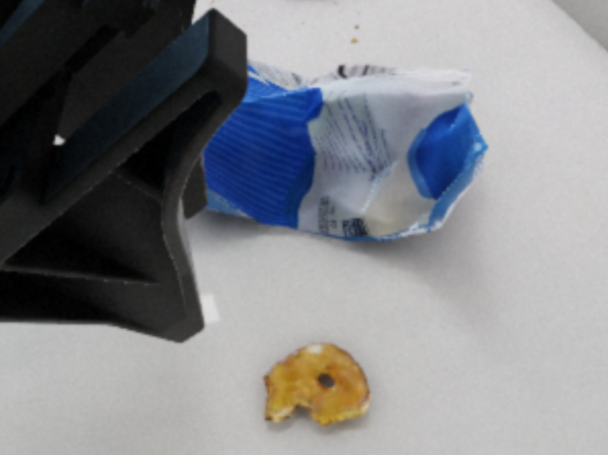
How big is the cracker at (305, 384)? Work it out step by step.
Actual size ≈ 4.1 cm
Endpoints: (265, 384), (368, 384)
Apparent size = 368 − 265 = 103 px
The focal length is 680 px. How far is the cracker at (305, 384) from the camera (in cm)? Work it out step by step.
Distance = focal length × actual size ÷ apparent size = 680 × 4.1 ÷ 103 = 27.1 cm
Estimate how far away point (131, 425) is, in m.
0.252
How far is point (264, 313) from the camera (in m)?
0.296
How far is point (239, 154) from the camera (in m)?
0.329
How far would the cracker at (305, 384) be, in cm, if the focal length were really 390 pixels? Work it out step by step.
Distance = focal length × actual size ÷ apparent size = 390 × 4.1 ÷ 103 = 15.5 cm
